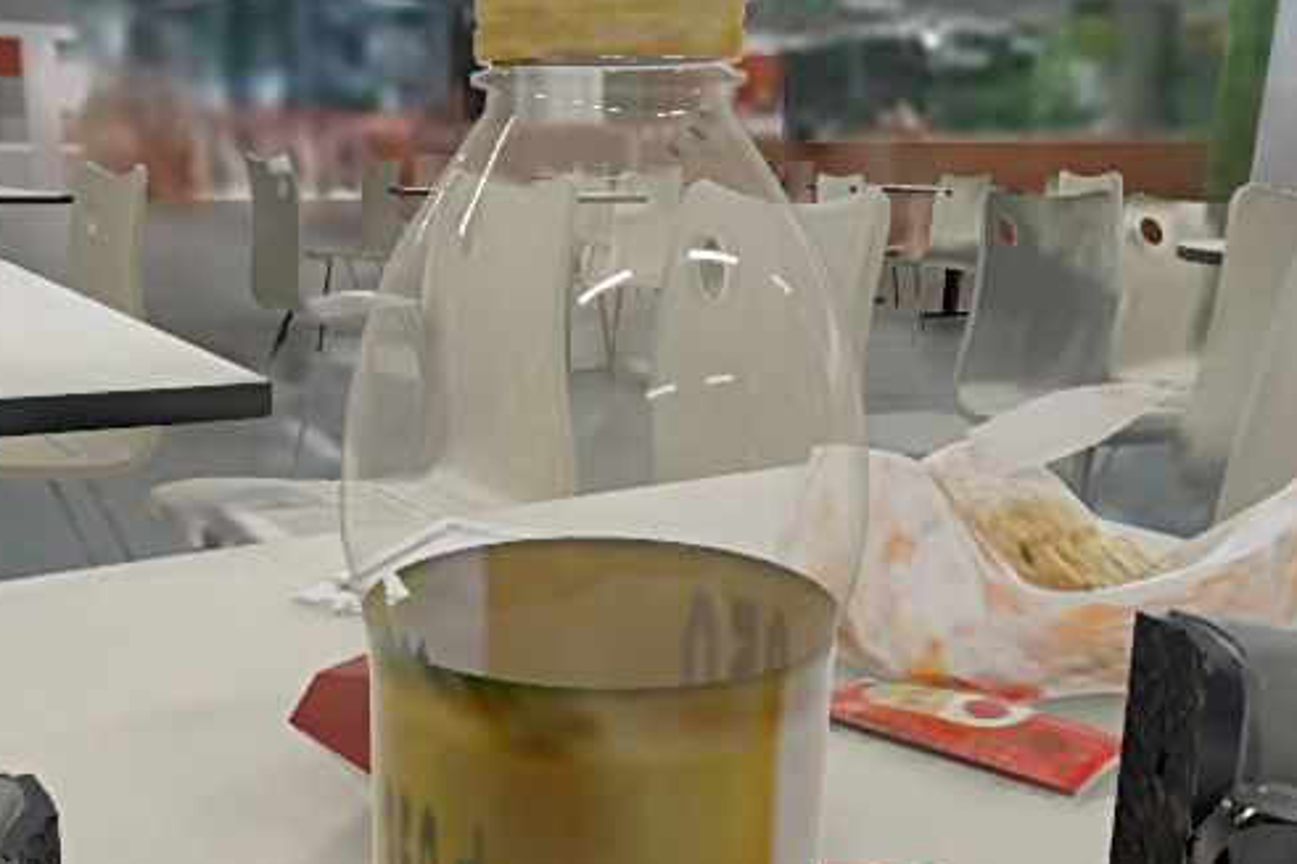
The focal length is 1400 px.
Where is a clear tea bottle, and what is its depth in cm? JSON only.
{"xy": [616, 749], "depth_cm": 14.6}
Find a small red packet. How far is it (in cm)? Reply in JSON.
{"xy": [952, 733], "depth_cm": 38.4}
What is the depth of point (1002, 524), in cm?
47.9
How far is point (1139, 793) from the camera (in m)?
0.12
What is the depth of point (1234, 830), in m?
0.09
